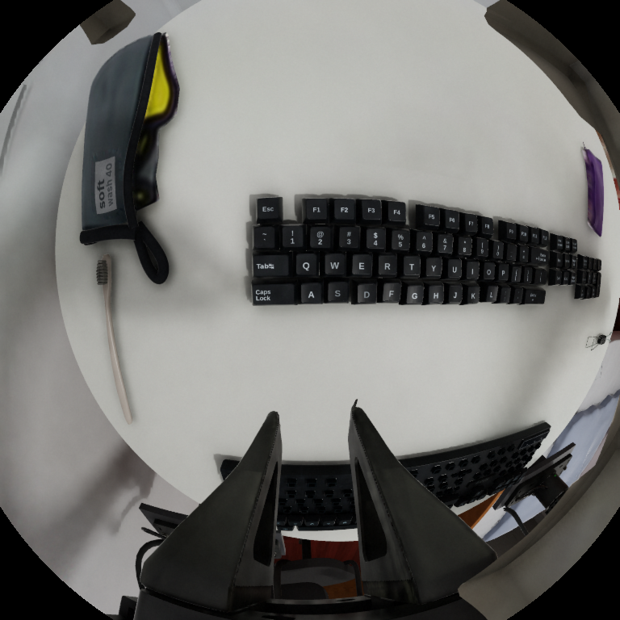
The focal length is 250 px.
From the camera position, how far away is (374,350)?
0.620 feet

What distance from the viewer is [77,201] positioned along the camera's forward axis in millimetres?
146

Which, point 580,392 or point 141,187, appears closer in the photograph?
point 141,187

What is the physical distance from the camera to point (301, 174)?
156 millimetres

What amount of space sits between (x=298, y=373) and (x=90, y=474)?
346 millimetres

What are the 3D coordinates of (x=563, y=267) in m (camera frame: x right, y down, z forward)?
(0.268, -0.045, 0.169)

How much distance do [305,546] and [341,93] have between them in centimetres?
178.3

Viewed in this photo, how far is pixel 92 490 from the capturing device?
19.3 centimetres

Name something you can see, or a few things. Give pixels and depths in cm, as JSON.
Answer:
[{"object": "backtick keycap", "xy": [261, 238], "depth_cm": 15.5}, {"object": "black keyboard", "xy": [459, 470], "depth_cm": 21.8}]

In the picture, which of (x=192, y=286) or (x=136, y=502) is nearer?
(x=192, y=286)

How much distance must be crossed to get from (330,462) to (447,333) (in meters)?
0.164

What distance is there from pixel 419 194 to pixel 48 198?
1.215 ft

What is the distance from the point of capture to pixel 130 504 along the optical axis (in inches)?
10.46

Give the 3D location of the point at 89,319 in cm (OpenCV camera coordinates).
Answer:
(-20.6, 0.9, 17.3)

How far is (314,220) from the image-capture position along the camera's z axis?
0.510 ft

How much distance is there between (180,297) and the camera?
17.3 cm

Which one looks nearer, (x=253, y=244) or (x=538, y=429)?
(x=253, y=244)

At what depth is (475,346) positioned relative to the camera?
19.3 cm
